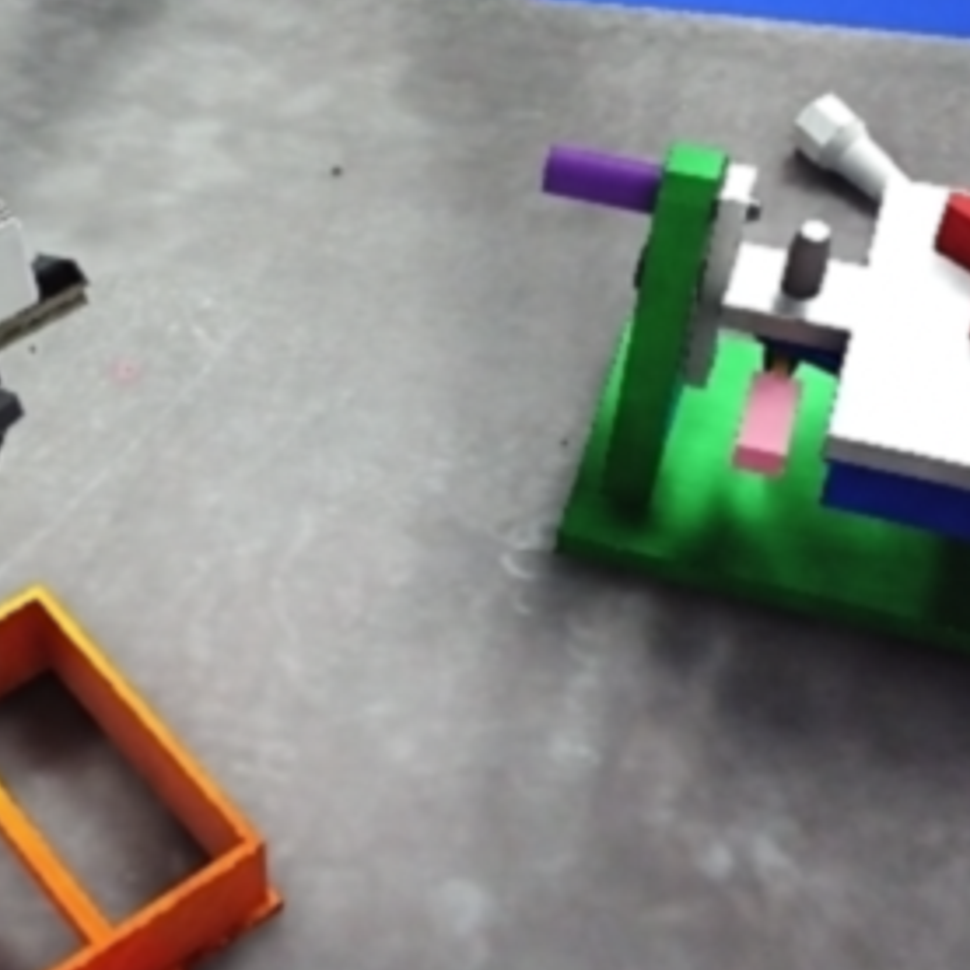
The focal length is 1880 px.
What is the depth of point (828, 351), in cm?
55.8
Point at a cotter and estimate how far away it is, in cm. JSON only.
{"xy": [775, 400], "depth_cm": 55.6}
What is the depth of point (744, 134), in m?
0.736
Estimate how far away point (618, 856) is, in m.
0.545
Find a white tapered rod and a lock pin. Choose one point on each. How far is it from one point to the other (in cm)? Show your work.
White tapered rod: pixel (821, 138), depth ≈ 70.7 cm
Lock pin: pixel (583, 183), depth ≈ 55.1 cm
Gap across the image ≈ 12.9 cm
Depth gap = 70.7 - 55.1 = 15.6 cm
Straight-line distance = √(gap across the image² + depth gap²) = √(12.9² + 15.6²) = 20.2 cm
